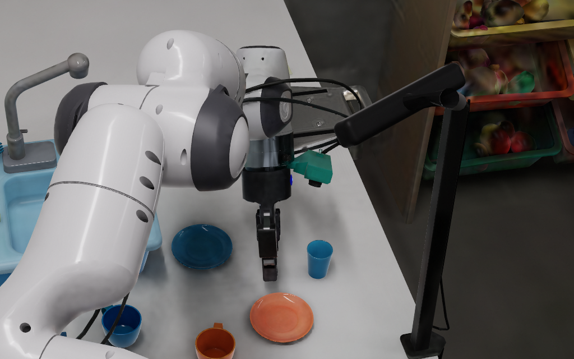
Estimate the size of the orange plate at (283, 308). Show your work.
Actual span ≈ 9.7 cm
Opposite edges: (250, 314), (313, 321)
Span in the image = √((313 − 250)² + (321 − 314)²) = 63 px
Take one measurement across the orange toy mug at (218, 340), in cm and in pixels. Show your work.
Actual span ≈ 5.7 cm
Opposite edges: (195, 340), (234, 340)
Span in the image = 234 − 195 = 39 px
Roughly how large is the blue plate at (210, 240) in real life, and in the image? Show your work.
Actual span ≈ 9.8 cm
Opposite edges: (171, 246), (232, 246)
Span in the image = 232 − 171 = 61 px
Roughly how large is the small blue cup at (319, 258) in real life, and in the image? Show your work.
Actual span ≈ 6.2 cm
Opposite edges: (319, 240), (319, 278)
Span in the image = 278 − 240 = 38 px
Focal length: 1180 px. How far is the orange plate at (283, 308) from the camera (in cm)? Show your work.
Distance from the camera = focal length × actual span ÷ span in the image = 1180 × 9.7 ÷ 63 = 181.7 cm
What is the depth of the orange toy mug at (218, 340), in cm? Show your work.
Distance from the camera = focal length × actual span ÷ span in the image = 1180 × 5.7 ÷ 39 = 172.5 cm
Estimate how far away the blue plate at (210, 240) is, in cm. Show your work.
Distance from the camera = focal length × actual span ÷ span in the image = 1180 × 9.8 ÷ 61 = 189.6 cm
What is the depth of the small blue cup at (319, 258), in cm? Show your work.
Distance from the camera = focal length × actual span ÷ span in the image = 1180 × 6.2 ÷ 38 = 192.5 cm
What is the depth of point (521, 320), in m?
2.695
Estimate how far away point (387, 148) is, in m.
2.960
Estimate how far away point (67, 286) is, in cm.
110.8
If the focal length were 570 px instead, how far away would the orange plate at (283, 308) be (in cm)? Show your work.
Distance from the camera = focal length × actual span ÷ span in the image = 570 × 9.7 ÷ 63 = 87.8 cm
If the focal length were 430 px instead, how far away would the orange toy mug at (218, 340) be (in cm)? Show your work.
Distance from the camera = focal length × actual span ÷ span in the image = 430 × 5.7 ÷ 39 = 62.8 cm
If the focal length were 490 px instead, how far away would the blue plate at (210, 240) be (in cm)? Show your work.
Distance from the camera = focal length × actual span ÷ span in the image = 490 × 9.8 ÷ 61 = 78.7 cm
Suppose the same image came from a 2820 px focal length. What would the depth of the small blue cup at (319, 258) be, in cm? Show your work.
Distance from the camera = focal length × actual span ÷ span in the image = 2820 × 6.2 ÷ 38 = 460.1 cm
